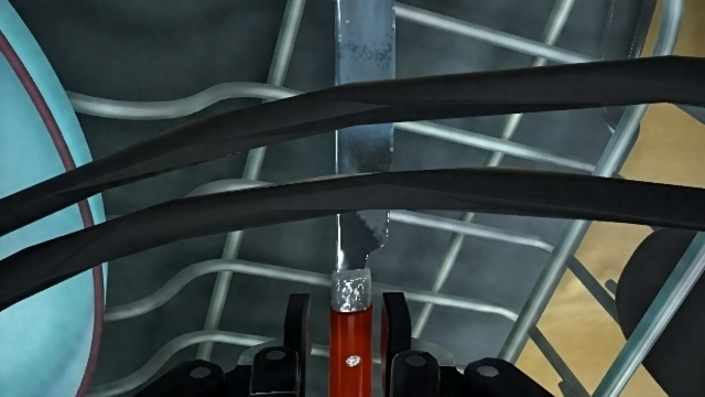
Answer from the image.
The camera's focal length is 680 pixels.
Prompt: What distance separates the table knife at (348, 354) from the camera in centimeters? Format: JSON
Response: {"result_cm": 22.6}

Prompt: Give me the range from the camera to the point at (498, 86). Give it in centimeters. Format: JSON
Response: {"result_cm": 4.6}

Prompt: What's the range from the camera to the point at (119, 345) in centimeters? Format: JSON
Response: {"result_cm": 25.7}

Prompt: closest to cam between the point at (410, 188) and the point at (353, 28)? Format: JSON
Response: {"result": "point at (410, 188)"}

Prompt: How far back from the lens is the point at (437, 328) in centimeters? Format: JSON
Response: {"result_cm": 28.2}

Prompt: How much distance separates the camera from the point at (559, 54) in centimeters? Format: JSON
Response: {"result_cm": 18.8}

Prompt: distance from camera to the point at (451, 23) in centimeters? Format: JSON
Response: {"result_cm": 18.0}

